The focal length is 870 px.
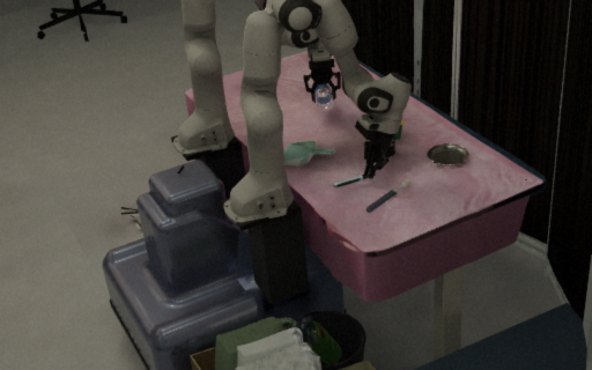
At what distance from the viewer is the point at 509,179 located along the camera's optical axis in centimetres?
279.5

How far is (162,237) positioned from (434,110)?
112.7 centimetres

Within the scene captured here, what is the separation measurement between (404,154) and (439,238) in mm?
446

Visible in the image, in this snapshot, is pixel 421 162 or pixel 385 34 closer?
pixel 421 162

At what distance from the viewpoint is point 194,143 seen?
10.136 ft

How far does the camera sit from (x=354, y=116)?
3.250m

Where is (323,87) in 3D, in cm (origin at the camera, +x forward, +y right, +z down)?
(321.3, 10.0, -36.1)

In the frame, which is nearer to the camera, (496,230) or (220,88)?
(496,230)

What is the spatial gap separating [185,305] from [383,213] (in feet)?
2.507

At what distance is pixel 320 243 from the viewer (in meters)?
2.781

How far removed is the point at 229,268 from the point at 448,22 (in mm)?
1388

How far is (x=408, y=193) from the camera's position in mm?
2776

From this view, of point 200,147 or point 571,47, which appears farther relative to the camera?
point 200,147

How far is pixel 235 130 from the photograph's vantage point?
127.32 inches

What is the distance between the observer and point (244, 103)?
2.586 m

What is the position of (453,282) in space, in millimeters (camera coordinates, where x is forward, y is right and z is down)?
(2811, 510, 315)

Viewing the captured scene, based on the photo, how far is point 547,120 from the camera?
324.4 centimetres
